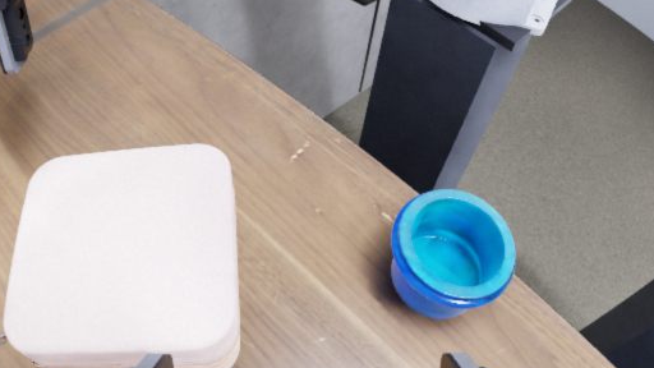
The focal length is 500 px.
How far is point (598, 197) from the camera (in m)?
1.473
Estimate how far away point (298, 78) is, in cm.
128.5
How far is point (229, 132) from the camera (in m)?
0.385
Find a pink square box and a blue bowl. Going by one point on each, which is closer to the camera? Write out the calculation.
Pink square box: at (151, 266), depth ≈ 18.9 cm
Blue bowl: at (434, 279), depth ≈ 27.4 cm
Depths: 18.9 < 27.4
Answer: pink square box
